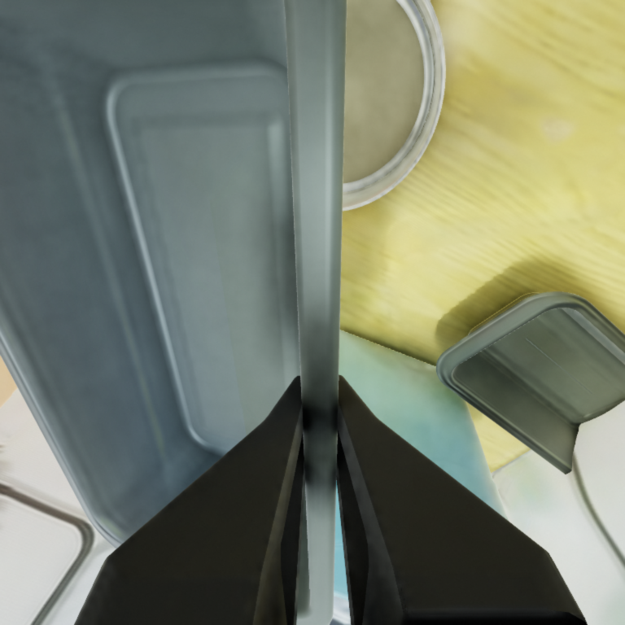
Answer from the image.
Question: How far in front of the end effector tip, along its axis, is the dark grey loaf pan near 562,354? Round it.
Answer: 19 centimetres

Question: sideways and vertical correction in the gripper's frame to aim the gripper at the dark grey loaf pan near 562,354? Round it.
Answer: right: 24 centimetres and down: 12 centimetres

